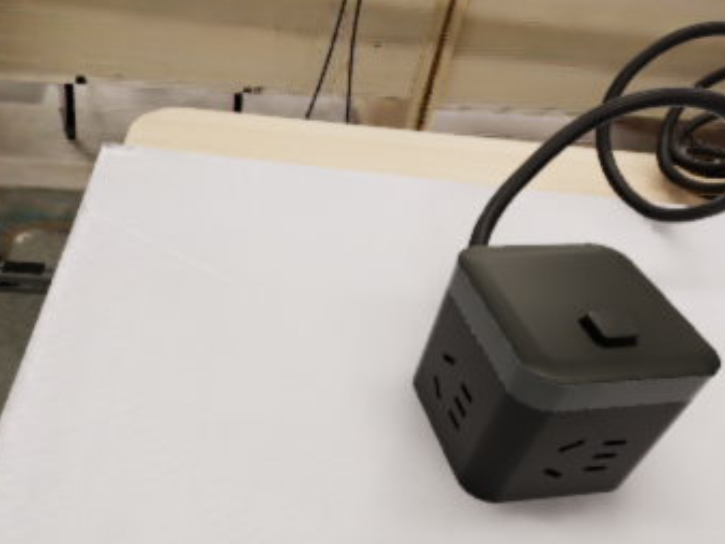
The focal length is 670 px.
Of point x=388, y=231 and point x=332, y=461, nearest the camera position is point x=332, y=461.
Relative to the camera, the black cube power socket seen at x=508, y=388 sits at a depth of 0.19 metres.
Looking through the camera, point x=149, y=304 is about 0.26 metres away.
